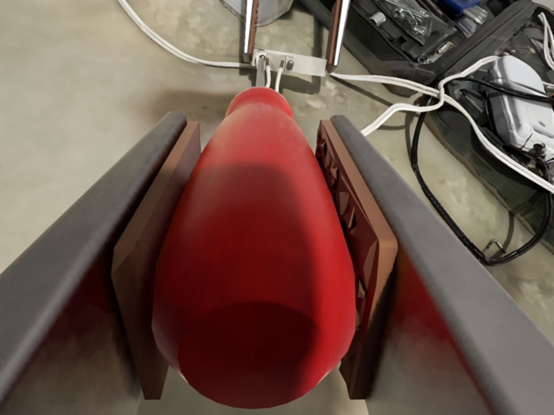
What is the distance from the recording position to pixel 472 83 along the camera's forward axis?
43.5 cm

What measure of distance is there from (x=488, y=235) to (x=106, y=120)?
32.9 centimetres

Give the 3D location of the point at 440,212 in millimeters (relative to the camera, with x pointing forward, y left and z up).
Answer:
(335, -141, -4)

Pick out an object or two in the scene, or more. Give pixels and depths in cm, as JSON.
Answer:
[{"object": "black cord", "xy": [533, 242], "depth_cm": 31.6}, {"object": "white cable", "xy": [394, 108], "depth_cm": 29.3}, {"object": "white cord", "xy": [548, 29], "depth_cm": 47.1}, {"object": "white connector", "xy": [316, 66], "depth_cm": 29.6}, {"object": "red screwdriver", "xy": [281, 331], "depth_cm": 3.6}]

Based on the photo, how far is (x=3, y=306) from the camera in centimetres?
2.9

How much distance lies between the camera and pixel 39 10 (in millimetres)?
282

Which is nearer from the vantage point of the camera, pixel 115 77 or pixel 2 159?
pixel 2 159

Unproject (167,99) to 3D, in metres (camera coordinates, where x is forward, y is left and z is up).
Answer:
(0.289, 0.081, 0.080)

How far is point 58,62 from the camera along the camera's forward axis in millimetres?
270

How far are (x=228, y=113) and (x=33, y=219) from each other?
169 millimetres

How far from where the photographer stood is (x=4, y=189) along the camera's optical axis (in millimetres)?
223

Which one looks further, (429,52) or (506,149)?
(429,52)

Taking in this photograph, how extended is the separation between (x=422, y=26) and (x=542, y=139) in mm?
165

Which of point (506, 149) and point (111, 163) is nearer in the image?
point (111, 163)

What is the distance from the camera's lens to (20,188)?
0.226 m

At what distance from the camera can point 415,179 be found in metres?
0.346

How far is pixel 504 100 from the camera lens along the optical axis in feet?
1.196

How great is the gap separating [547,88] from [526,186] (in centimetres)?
17.4
